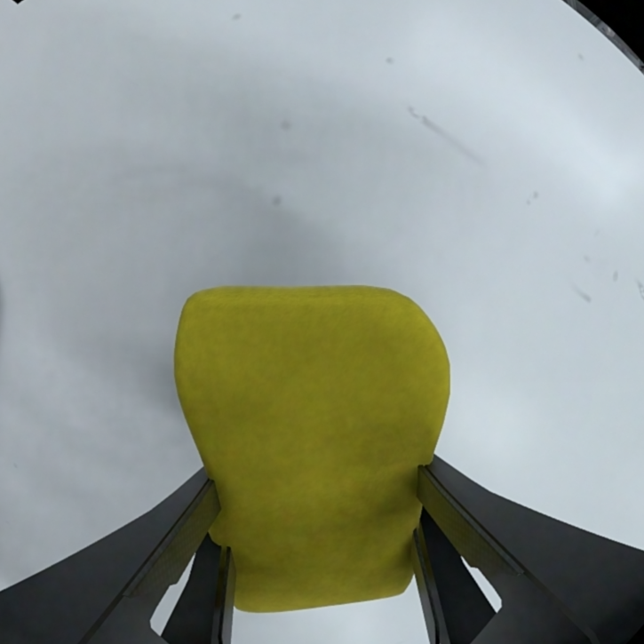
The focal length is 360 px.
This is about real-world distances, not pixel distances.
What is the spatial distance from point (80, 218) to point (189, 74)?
83 millimetres

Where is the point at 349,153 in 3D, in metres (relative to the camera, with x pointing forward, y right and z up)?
(0.141, 0.012, 0.070)

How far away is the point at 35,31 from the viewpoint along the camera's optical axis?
115 millimetres

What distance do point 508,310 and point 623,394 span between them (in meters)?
0.113

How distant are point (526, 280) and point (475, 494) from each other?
124mm

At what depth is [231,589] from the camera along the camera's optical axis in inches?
2.92

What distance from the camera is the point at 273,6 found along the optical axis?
125 millimetres

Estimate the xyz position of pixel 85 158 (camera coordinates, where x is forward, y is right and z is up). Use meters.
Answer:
(0.134, -0.111, 0.075)

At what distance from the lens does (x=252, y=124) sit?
13.6cm

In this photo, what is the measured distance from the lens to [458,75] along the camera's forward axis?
5.34 inches

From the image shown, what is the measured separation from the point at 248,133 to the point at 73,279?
10.5cm

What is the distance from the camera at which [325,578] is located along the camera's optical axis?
0.270ft

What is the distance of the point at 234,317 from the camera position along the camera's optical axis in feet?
0.237

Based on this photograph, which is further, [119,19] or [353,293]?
[119,19]

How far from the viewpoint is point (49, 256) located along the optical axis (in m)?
0.141

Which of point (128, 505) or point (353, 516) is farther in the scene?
point (128, 505)
